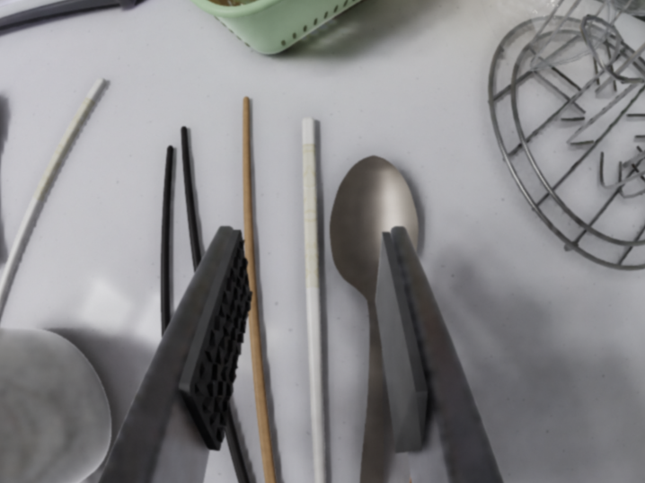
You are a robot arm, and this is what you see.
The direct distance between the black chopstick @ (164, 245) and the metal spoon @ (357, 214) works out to 3.4 inches.
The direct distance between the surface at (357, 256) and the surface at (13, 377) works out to 5.7 inches.
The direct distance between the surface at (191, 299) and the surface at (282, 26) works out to 5.2 inches.
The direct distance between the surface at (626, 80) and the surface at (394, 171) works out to 3.9 inches.
